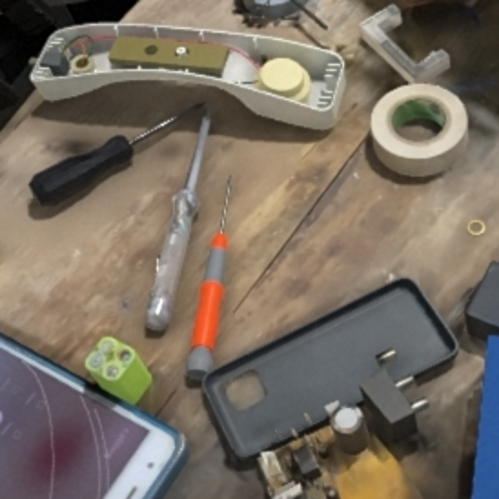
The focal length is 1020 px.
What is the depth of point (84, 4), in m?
1.26
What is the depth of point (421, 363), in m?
0.56
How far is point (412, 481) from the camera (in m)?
0.52
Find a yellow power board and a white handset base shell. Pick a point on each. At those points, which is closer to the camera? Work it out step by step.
Yellow power board: pixel (328, 474), depth: about 52.5 cm
White handset base shell: pixel (308, 95), depth: about 66.4 cm
Comparison: 52.5 < 66.4
Closer to the camera: yellow power board
